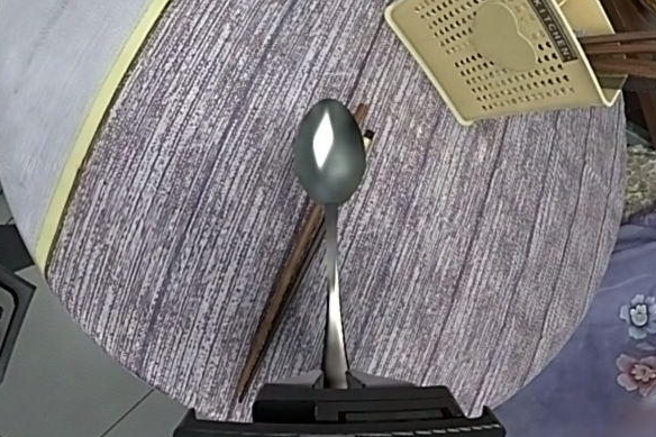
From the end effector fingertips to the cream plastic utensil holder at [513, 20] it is 10.4 inches.
